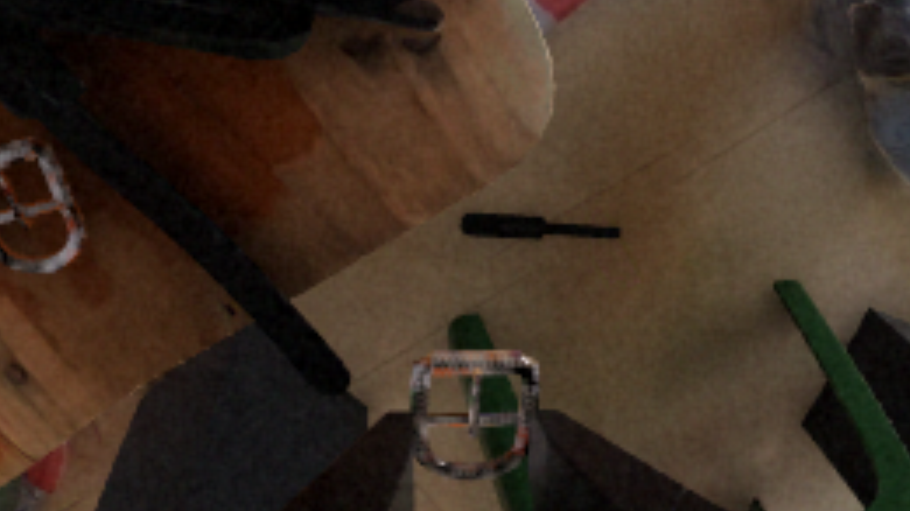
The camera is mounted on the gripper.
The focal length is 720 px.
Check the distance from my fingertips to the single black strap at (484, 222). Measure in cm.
Estimated at 42.9cm.
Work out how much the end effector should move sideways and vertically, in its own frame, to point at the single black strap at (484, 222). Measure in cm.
Shift 4.6cm to the right and 6.1cm down.
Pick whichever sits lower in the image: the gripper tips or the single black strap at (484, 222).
The gripper tips are lower in the image.
